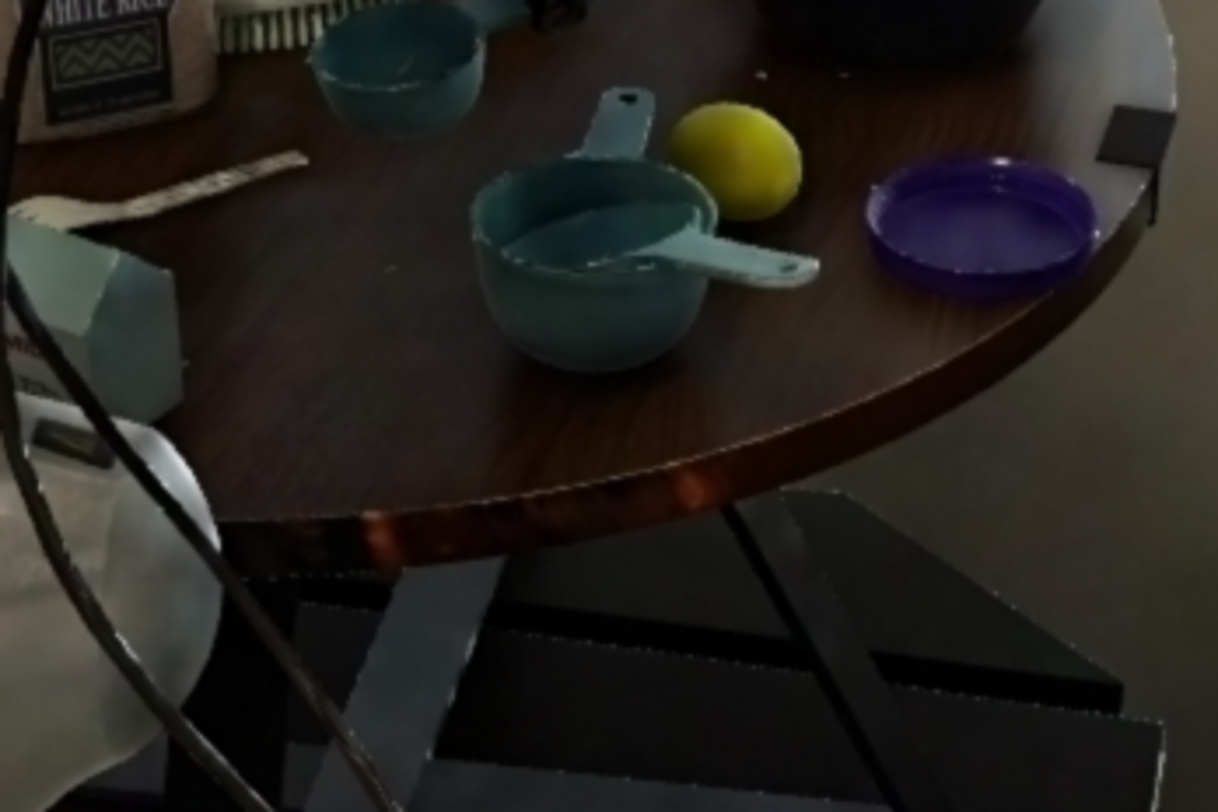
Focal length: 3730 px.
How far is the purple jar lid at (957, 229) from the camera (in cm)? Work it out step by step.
Physical span ≈ 9.4 cm
Edges: (868, 229), (1098, 229)
Apparent span = 1098 − 868 = 230 px
Depth = focal length × physical span ÷ apparent span = 3730 × 9.4 ÷ 230 = 152.4 cm
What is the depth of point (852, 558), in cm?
206.1
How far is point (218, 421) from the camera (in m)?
1.36
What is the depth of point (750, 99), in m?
1.60
